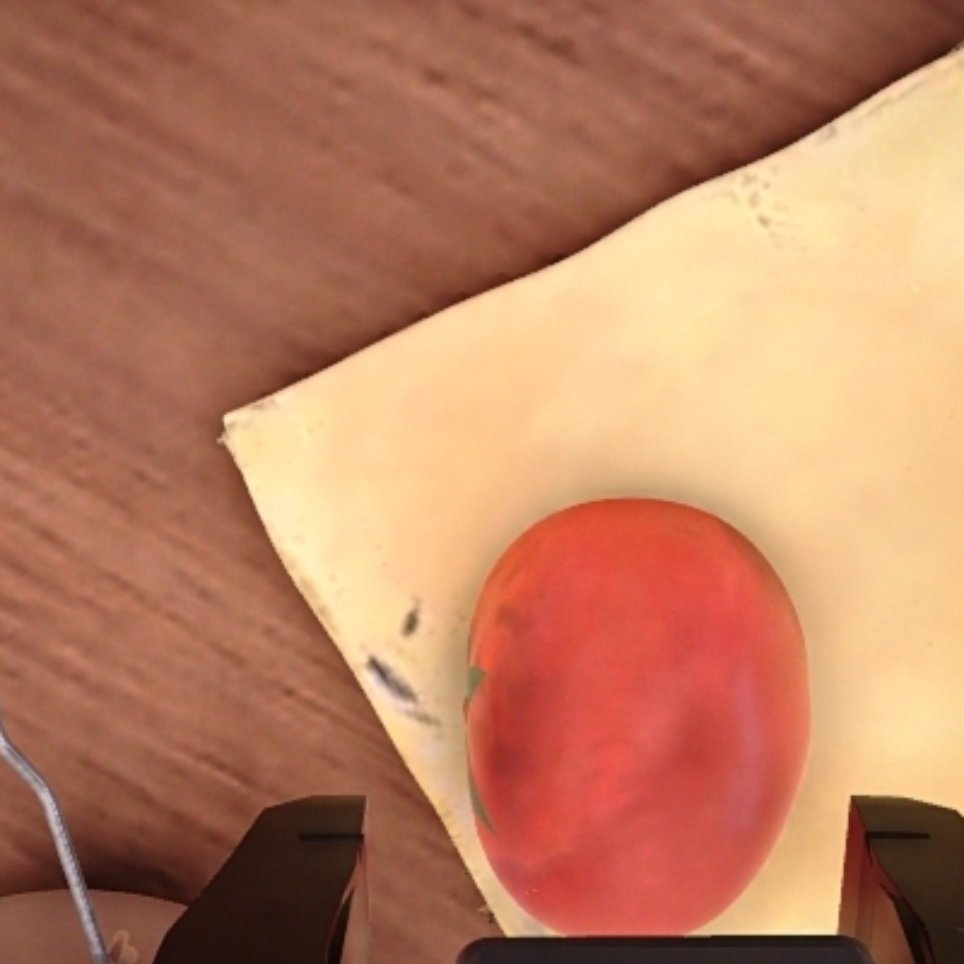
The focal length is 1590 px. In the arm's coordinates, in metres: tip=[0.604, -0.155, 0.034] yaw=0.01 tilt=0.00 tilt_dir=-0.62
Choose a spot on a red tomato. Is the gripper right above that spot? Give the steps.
Red tomato: pixel (596, 729)
Going straight down, the gripper lands at: (603, 834)
Error right in the image ≈ -0.001 m
Error up in the image ≈ 0.013 m
Image right, in the arm's axes = (cos(yaw), sin(yaw)) = (cos(0.01), sin(0.01)) = (1.000, 0.010)
Image up, in the arm's axes = (-sin(yaw), cos(yaw)) = (-0.010, 1.000)
Move = error right * image right + error up * image up = -0.001 * (1.000, 0.010) + 0.013 * (-0.010, 1.000) = (-0.001, 0.013) m
New position = tip + move = (0.604, -0.155) + (-0.001, 0.013) = (0.603, -0.142) m
Distance to move = sqrt((-0.001)^2 + 0.013^2) = 0.013 m
Lined up (within 0.02 m)? 0.013 < 0.02, so yes
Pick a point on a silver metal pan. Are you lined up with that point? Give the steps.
Silver metal pan: pixel (95, 938)
Going straight down, the gripper lands at: (603, 834)
Error right in the image ≈ -0.062 m
Error up in the image ≈ -0.020 m
Image right, in the arm's axes = (cos(yaw), sin(yaw)) = (cos(0.01), sin(0.01)) = (1.000, 0.010)
Image up, in the arm's axes = (-sin(yaw), cos(yaw)) = (-0.010, 1.000)
Move = error right * image right + error up * image up = -0.062 * (1.000, 0.010) + (-0.020) * (-0.010, 1.000) = (-0.062, -0.021) m
New position = tip + move = (0.604, -0.155) + (-0.062, -0.021) = (0.542, -0.176) m
Distance to move = sqrt((-0.062)^2 + (-0.021)^2) = 0.065 m
Lined up (within 0.02 m)? 0.065 >= 0.02, so no
